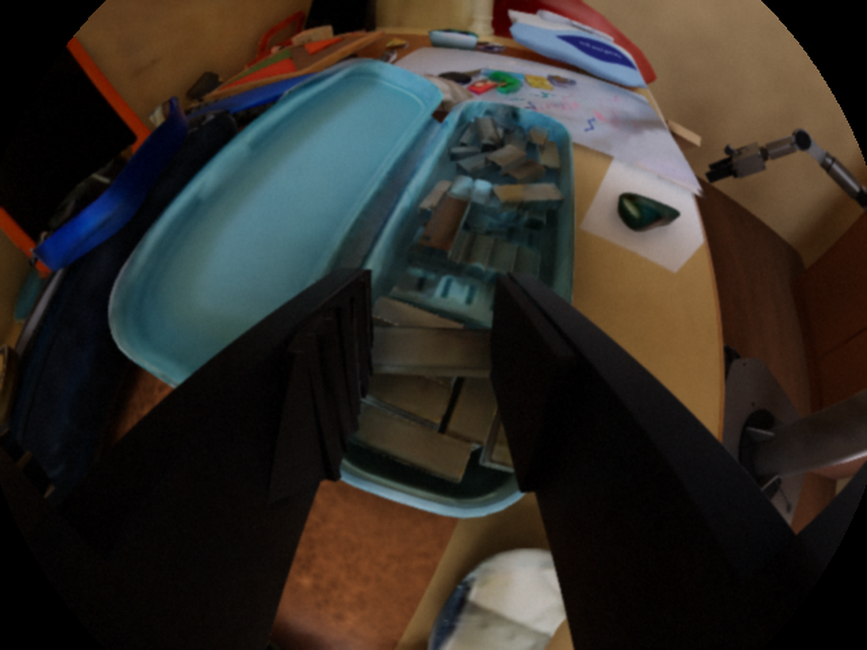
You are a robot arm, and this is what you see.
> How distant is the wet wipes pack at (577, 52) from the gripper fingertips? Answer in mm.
363 mm
